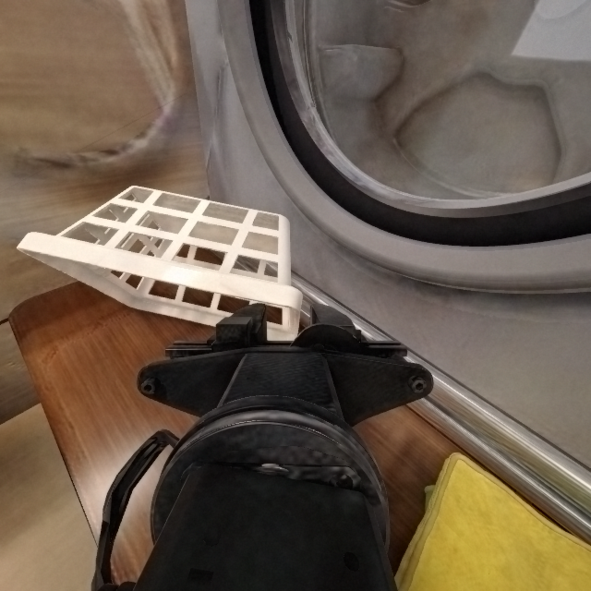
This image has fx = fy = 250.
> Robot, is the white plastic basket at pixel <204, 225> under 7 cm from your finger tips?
No
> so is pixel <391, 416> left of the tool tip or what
No
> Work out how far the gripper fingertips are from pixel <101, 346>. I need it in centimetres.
Roughly 14.9 cm
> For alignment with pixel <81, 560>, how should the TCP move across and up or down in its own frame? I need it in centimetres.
Left: 16.5 cm, down: 19.4 cm
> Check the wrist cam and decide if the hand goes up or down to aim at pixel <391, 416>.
Down
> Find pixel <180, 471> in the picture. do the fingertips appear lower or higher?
Higher
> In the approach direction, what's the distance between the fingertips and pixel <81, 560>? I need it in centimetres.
Roughly 1.6 cm
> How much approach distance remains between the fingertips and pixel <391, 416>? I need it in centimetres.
Roughly 1.3 cm
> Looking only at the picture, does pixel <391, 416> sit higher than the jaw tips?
No
